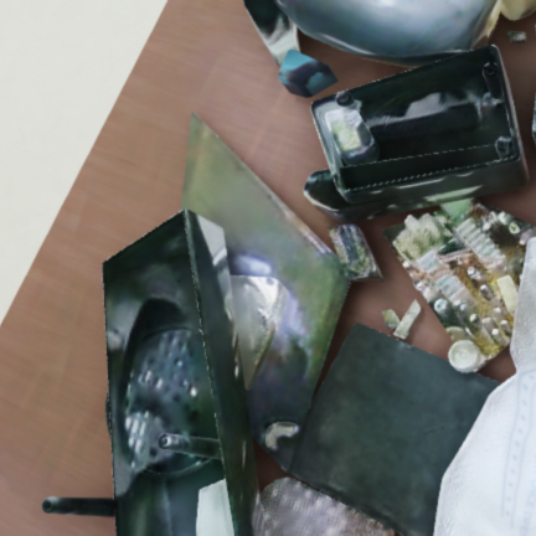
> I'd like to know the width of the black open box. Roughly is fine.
About 3 in.
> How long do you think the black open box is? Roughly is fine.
About 4 in.
